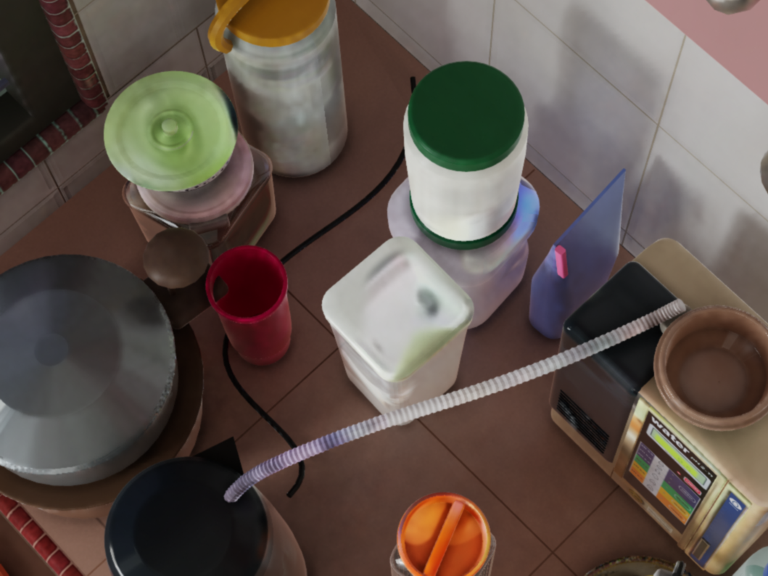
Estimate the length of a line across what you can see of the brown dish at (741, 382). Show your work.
Actual size ≈ 10.3 cm
Edge pixels: (719, 305), (719, 430)
Apparent size = 430 − 305 = 125 px
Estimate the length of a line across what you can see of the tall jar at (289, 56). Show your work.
Actual size ≈ 11.0 cm
Edge pixels: (225, 60), (340, 53)
Apparent size = √((340 − 225)² + (60 − 53)²) = 115 px
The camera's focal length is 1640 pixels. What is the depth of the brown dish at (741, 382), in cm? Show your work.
Distance = focal length × actual size ÷ apparent size = 1640 × 10.3 ÷ 125 = 135.1 cm
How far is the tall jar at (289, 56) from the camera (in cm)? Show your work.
Distance = focal length × actual size ÷ apparent size = 1640 × 11.0 ÷ 115 = 156.9 cm
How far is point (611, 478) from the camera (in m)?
1.620
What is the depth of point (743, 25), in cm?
65.0
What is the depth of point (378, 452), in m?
1.625
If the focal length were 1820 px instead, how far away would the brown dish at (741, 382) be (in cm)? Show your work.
Distance = focal length × actual size ÷ apparent size = 1820 × 10.3 ÷ 125 = 150.0 cm
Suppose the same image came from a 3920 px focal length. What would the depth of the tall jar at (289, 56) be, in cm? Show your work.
Distance = focal length × actual size ÷ apparent size = 3920 × 11.0 ÷ 115 = 375.0 cm
